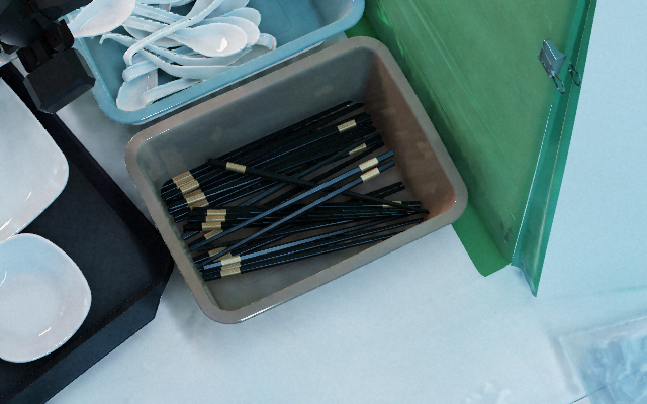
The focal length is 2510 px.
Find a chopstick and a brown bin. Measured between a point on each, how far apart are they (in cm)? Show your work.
Chopstick: pixel (260, 174), depth ≈ 261.9 cm
Brown bin: pixel (398, 122), depth ≈ 261.3 cm
Offset across the image ≈ 15.4 cm
Depth offset = 261.9 − 261.3 = 0.6 cm
Distance = √(offset across the image² + depth offset²) = √(15.4² + 0.6²) = 15.4 cm
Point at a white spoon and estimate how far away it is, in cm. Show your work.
Position in the image: (230, 35)
Edges: (173, 39), (247, 39)
Size in the image = 247 − 173 = 74 px
Physical size ≈ 8.2 cm
Distance from the camera = focal length × physical size / size in the image = 2510 × 8.2 / 74 = 278.1 cm
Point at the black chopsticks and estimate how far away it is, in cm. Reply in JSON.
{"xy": [229, 154], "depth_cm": 263.8}
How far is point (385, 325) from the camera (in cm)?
258.8
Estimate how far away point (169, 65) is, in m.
2.643
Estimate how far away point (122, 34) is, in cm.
268.9
